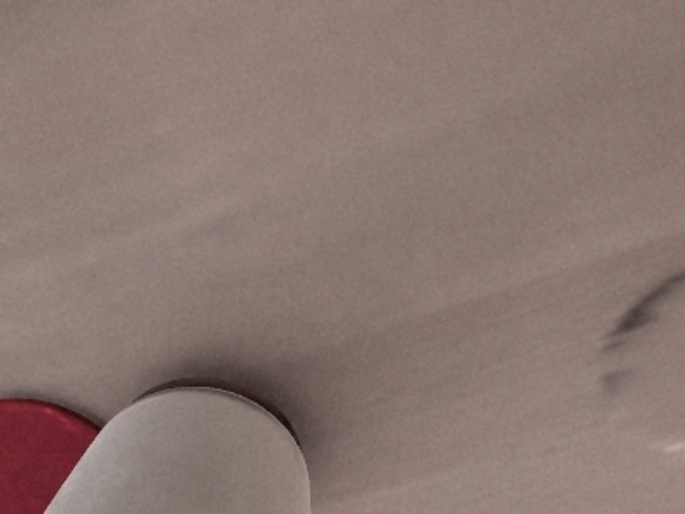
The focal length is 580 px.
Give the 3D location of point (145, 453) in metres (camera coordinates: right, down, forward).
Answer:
(-0.056, 0.057, 0.154)

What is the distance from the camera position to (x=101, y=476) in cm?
14.7

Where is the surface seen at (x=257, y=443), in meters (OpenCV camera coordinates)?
(-0.028, 0.060, 0.174)

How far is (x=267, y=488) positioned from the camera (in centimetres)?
15.9

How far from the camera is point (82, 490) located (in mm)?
144

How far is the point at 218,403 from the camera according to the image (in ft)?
0.604

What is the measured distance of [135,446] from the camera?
0.158m

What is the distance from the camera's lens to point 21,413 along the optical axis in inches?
8.49

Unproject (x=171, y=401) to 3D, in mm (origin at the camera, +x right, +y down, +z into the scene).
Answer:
(-57, 49, 182)

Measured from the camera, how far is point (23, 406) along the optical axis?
0.214 m

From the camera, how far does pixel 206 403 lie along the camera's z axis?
0.598 ft

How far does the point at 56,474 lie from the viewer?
0.224 m
